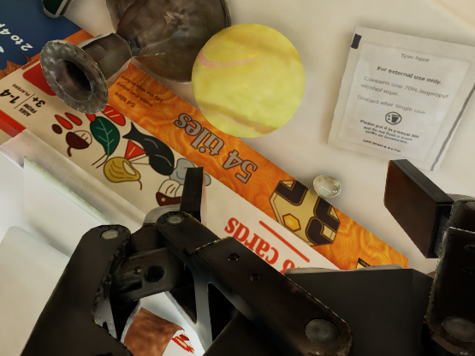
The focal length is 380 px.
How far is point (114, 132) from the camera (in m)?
0.24
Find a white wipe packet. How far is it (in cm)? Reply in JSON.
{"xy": [382, 76], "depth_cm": 21.1}
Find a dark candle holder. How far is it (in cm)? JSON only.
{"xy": [144, 4], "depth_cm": 22.7}
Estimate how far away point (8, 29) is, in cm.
26.7
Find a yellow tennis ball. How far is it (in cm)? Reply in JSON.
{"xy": [250, 94], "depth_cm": 19.0}
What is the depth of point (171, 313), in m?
0.24
